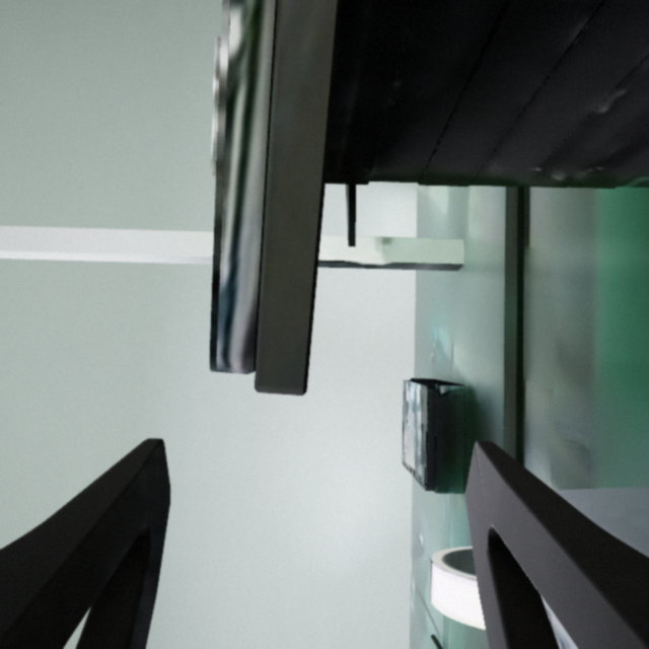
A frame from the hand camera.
### The point at [504, 599] — depth?
0.100 m

### Measure the straight-line distance from the point at [63, 534] to the point at [585, 102].
0.244 m

### How far is the point at [433, 369] from where the picture was taken?
1.185 m

### the depth at the point at [63, 534]?
0.078 m

### How far away does the point at [436, 25] sit from the point where this was shot?
0.208 m

### Range to the point at [613, 539]?
0.078 m

### How far away does the point at [371, 20] sit from the point where this was shot?
0.205 m

### is the camera less than 0.1 m away from the point at [585, 102]
Answer yes or no.
no

